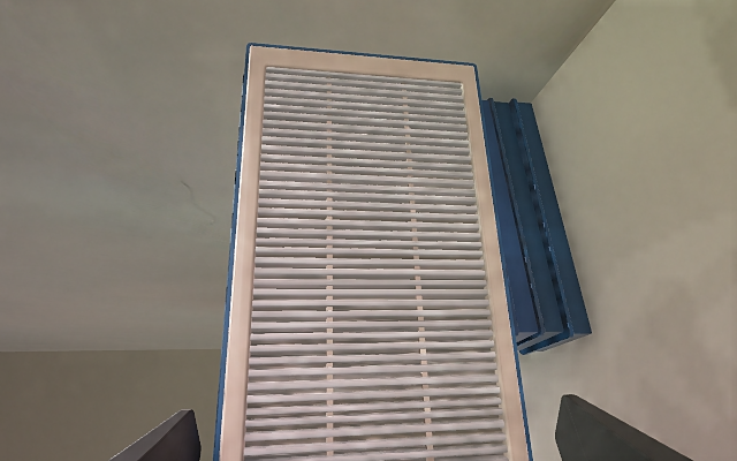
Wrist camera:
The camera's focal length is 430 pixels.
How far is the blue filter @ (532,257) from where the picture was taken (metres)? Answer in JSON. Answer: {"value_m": 0.310}
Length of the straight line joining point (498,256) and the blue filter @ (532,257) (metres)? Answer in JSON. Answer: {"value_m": 0.196}
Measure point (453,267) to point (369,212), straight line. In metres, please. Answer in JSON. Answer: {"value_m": 0.031}
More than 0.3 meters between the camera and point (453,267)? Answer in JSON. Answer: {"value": false}
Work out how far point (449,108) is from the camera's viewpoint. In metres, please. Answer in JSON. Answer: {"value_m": 0.150}
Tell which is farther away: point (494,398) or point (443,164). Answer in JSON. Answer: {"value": "point (443,164)"}
